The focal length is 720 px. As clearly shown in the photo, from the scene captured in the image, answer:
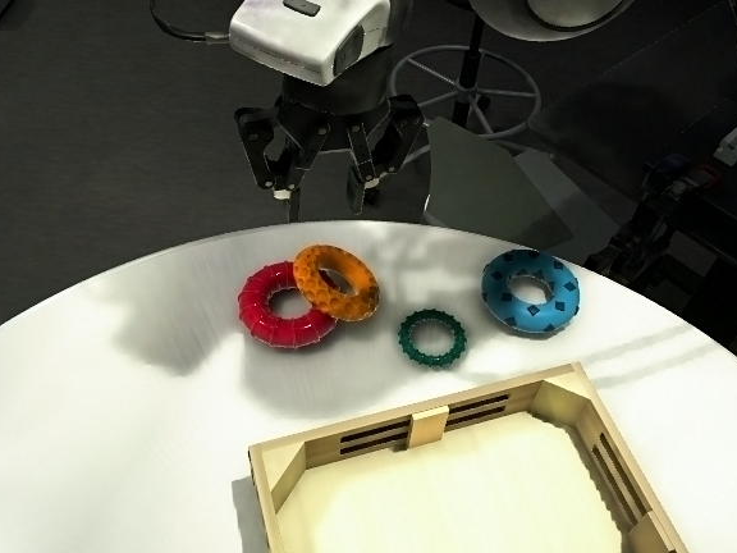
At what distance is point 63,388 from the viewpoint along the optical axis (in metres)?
0.619

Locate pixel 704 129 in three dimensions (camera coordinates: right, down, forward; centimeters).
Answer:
(41.8, -18.2, 87.9)

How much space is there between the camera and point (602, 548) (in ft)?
1.802

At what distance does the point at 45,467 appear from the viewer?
57.3cm

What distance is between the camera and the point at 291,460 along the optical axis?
53.0cm

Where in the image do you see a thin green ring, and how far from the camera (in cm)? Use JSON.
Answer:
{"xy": [403, 339], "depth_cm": 65.6}

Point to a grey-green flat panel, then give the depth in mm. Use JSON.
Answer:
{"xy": [489, 199], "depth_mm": 1670}

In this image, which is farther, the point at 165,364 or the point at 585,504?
the point at 165,364

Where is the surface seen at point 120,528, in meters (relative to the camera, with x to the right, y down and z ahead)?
(-0.185, 0.188, 0.546)

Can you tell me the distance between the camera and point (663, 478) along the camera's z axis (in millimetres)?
593

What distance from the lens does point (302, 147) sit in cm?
52.5

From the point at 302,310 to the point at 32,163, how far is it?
192.9 centimetres

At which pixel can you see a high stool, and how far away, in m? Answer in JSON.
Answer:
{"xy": [474, 55], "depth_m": 2.088}

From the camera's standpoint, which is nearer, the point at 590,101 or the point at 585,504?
the point at 585,504

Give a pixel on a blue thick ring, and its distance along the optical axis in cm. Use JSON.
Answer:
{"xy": [548, 273], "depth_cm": 70.2}

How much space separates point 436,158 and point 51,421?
125.1cm

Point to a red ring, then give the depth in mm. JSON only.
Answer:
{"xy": [260, 295], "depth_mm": 664}

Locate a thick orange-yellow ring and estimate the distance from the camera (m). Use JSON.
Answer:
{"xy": [302, 264], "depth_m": 0.651}

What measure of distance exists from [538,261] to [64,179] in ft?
6.320

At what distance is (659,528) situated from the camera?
1.675 ft

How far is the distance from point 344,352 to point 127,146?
6.372 ft

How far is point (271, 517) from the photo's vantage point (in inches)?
19.76

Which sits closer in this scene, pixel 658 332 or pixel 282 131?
pixel 658 332
